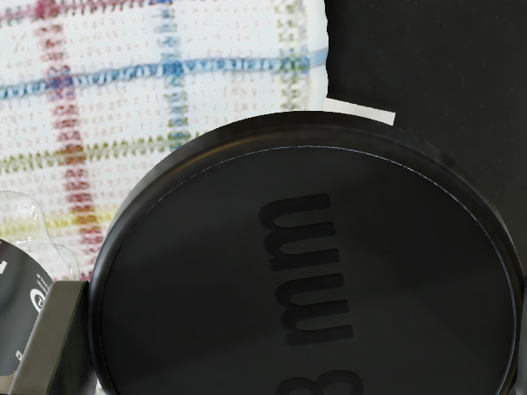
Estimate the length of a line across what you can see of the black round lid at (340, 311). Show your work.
Physical span ~ 7.6 cm
Opposite edges: (88, 287), (520, 329)
Span in pixels = sqrt((520 - 88)**2 + (329 - 287)**2) = 434 px
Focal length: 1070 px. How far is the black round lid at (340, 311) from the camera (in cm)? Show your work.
Distance from the camera = focal length * physical span / span in pixels = 1070 * 7.6 / 434 = 18.7 cm
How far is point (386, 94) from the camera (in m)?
0.411
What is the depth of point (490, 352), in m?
0.192
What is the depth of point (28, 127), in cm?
41.2
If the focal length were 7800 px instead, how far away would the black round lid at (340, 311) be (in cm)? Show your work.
Distance from the camera = focal length * physical span / span in pixels = 7800 * 7.6 / 434 = 136.6 cm
